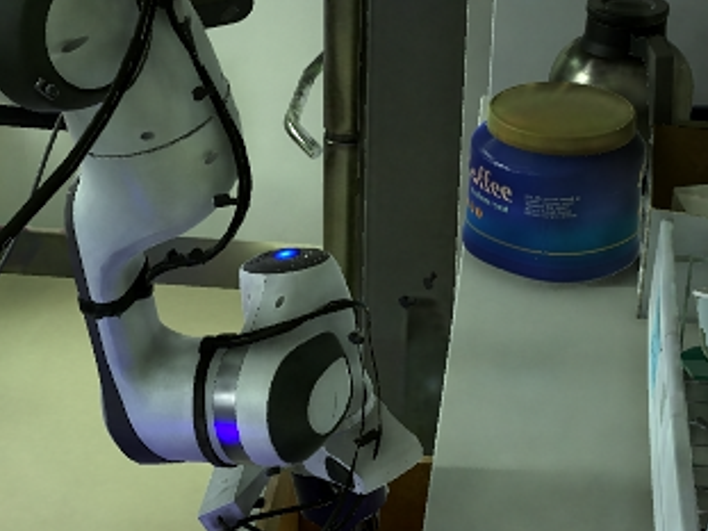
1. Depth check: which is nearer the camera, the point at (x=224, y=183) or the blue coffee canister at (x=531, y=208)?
the point at (x=224, y=183)
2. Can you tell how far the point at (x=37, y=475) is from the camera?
2.91 m
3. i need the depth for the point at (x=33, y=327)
3.35 m
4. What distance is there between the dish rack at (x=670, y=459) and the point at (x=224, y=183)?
0.39 m
